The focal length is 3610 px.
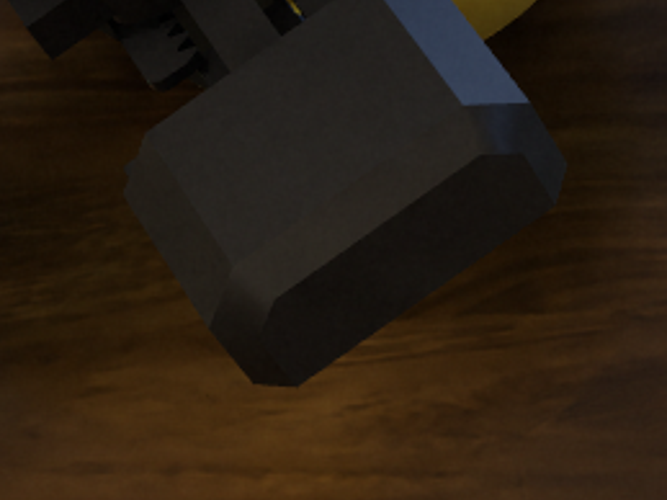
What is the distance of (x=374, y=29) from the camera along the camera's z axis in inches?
22.55

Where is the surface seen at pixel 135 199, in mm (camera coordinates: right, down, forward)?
(-32, -8, 584)

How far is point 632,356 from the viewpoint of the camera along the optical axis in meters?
0.726

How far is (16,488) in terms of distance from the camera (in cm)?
70.9

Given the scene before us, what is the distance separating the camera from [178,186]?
57.2cm

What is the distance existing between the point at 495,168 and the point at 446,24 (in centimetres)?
2.7

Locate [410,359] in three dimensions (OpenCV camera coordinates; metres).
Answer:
(0.016, 0.022, 0.727)

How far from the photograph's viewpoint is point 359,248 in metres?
0.561

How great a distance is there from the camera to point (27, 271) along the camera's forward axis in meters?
0.747

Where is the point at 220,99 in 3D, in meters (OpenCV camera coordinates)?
(-0.018, -0.024, 0.578)

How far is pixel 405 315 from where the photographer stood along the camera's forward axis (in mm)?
735

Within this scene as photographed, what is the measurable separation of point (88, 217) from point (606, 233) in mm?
108

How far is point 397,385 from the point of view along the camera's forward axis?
28.47 inches

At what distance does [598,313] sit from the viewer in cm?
73.4
